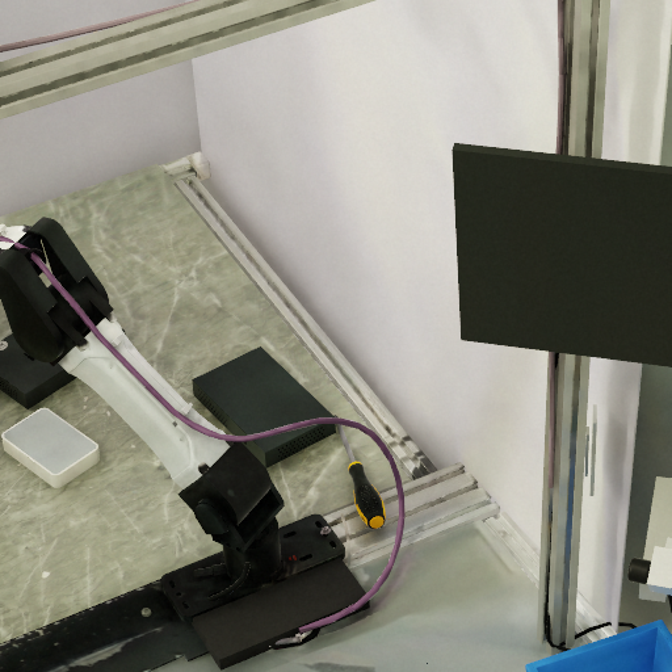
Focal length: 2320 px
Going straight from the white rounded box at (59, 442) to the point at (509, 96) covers 2.5ft.
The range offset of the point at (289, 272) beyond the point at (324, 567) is 1.5ft.
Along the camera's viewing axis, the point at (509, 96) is 7.5ft out.
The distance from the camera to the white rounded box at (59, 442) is 8.9ft.
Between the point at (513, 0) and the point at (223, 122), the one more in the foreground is the point at (513, 0).
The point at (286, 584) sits 8.4ft from the camera.
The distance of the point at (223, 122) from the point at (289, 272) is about 0.7ft.
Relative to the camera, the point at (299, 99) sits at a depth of 9.1ft.
